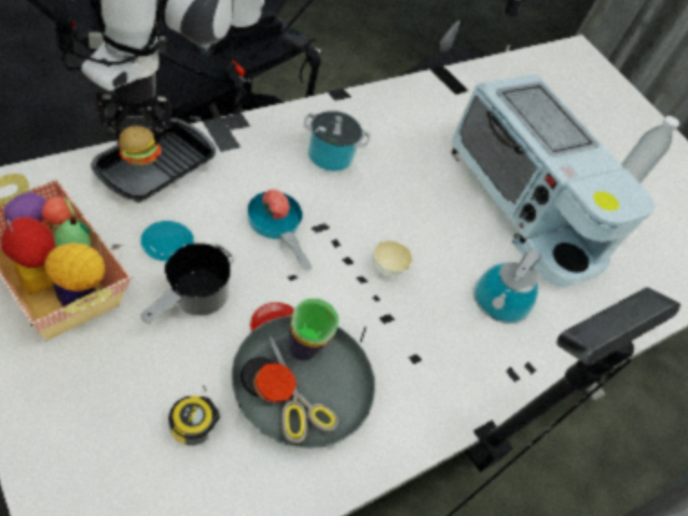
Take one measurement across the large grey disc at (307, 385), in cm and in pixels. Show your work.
True size ~ 24.9 cm
Edges: (231, 366), (372, 401)
Size in the image = sqrt((372 - 231)**2 + (401 - 366)**2) = 145 px
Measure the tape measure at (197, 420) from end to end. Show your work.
True size ~ 8.2 cm
Edges: (168, 420), (220, 420)
Size in the image = 220 - 168 = 52 px
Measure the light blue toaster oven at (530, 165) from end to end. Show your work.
True size ~ 44.6 cm
Edges: (469, 100), (613, 253)
Size in the image = sqrt((613 - 469)**2 + (253 - 100)**2) = 210 px
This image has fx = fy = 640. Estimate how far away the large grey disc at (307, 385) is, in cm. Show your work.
Distance from the camera = focal length * true size / size in the image = 640 * 24.9 / 145 = 109.9 cm
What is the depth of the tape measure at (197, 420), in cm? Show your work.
Distance from the camera = focal length * true size / size in the image = 640 * 8.2 / 52 = 100.9 cm
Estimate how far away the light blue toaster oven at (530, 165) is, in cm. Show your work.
Distance from the camera = focal length * true size / size in the image = 640 * 44.6 / 210 = 135.9 cm
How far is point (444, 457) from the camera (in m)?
1.088
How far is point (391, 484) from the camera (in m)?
1.045
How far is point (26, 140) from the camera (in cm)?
234.7
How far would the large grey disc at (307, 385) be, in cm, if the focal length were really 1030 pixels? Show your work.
Distance from the camera = focal length * true size / size in the image = 1030 * 24.9 / 145 = 176.9 cm
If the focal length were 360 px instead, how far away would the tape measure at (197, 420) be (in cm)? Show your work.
Distance from the camera = focal length * true size / size in the image = 360 * 8.2 / 52 = 56.8 cm
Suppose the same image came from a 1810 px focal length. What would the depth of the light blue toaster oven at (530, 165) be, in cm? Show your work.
Distance from the camera = focal length * true size / size in the image = 1810 * 44.6 / 210 = 384.4 cm
